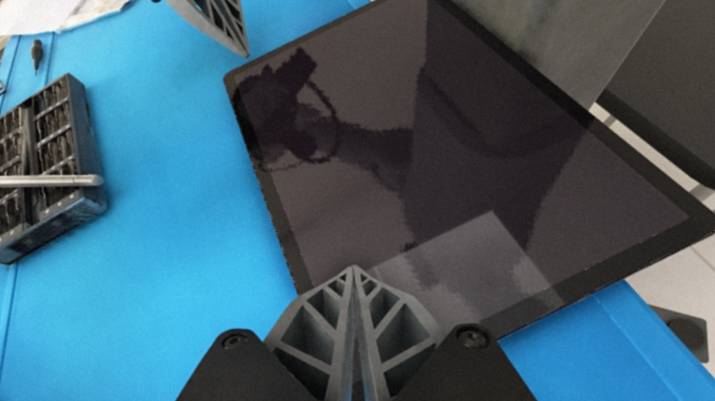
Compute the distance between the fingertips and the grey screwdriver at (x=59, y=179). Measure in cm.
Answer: I'd put it at 20.2 centimetres.
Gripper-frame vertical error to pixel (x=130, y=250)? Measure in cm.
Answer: It's 1.2 centimetres down in the gripper's frame.
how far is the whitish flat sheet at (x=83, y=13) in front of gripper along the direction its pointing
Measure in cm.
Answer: About 27.1 centimetres.
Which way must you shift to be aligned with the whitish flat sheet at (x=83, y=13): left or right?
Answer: From what I can see, left.
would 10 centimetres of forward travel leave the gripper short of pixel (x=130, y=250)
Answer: No
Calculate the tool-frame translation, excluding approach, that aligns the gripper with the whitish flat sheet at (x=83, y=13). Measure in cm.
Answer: Shift 29.5 centimetres left and 18.0 centimetres up.
